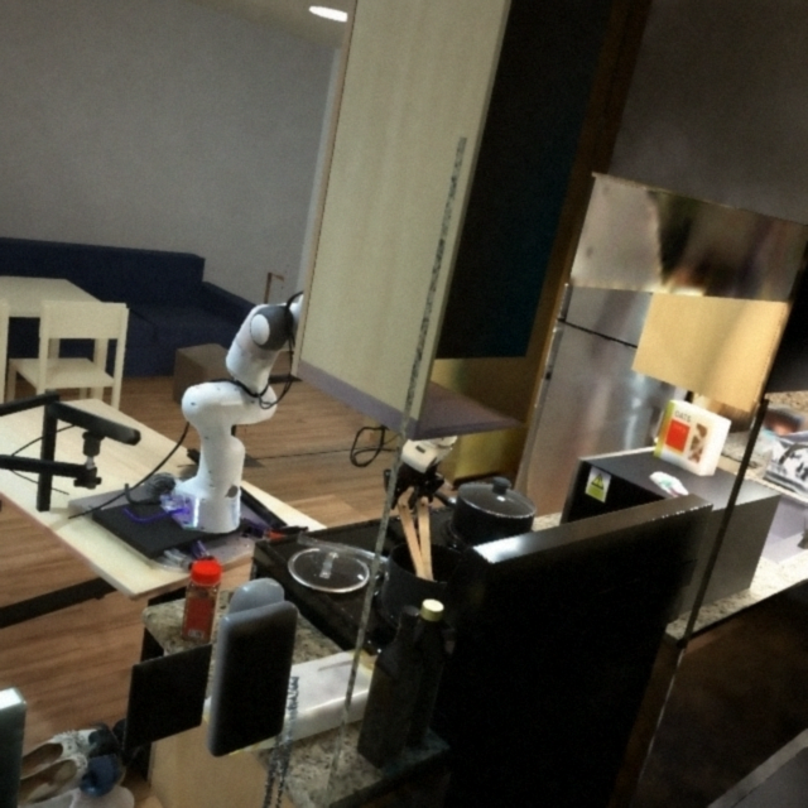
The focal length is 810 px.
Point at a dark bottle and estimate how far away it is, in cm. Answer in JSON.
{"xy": [404, 681], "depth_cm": 126.8}
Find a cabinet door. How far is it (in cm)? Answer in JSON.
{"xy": [335, 123], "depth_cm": 117.4}
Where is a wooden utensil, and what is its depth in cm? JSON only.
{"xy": [412, 538], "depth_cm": 172.0}
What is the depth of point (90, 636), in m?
2.879
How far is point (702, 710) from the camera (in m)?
2.994
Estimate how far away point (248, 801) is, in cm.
143.7
